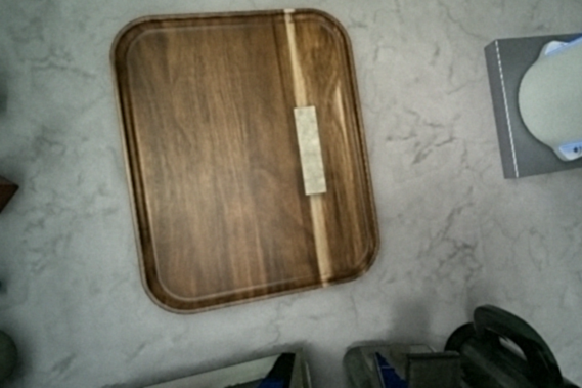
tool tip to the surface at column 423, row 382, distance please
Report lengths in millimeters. 202
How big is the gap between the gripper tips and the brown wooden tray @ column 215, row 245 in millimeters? 293
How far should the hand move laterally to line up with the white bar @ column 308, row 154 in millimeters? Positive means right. -30
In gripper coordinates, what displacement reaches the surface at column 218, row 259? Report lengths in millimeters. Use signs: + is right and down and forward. [-153, 16, 247]
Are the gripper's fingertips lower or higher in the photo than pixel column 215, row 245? lower
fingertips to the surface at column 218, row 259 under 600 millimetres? yes
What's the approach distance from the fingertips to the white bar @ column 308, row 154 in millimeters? 262
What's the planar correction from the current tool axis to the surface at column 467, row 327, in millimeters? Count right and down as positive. [213, 135]
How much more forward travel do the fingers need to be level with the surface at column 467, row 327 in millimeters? 294
